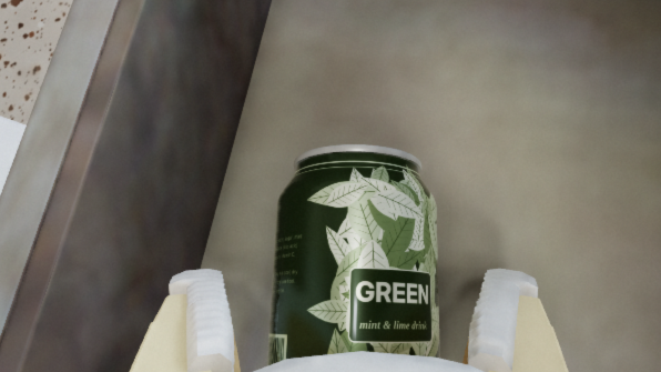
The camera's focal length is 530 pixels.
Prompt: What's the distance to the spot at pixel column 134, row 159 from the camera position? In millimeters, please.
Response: Close to 197 mm.

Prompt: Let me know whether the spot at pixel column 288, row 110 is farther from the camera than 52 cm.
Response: no

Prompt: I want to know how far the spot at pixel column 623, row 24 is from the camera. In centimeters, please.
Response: Estimated at 25.2 cm.

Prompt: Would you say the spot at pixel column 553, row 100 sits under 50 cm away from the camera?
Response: yes

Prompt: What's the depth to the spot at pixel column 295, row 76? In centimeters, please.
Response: Close to 27.9 cm.

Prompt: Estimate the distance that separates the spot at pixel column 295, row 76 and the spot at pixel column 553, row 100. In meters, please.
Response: Around 0.131 m.

